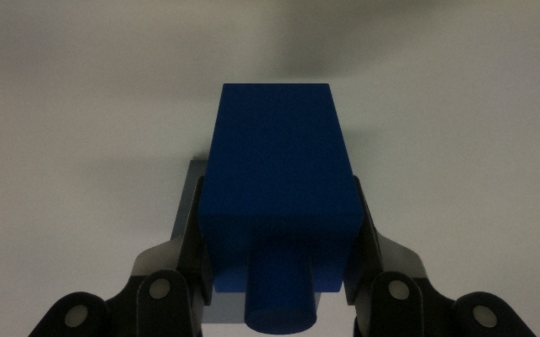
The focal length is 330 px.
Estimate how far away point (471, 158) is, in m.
0.239
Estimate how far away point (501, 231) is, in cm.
30.1
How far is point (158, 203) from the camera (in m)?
0.272
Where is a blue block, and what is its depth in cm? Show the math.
Pixel: (279, 193)
Edge pixels: (198, 209), (362, 209)
Size in the image = 362 − 198 = 164 px
True size ≈ 4.4 cm
Distance = focal length × true size ÷ size in the image = 330 × 4.4 ÷ 164 = 8.9 cm
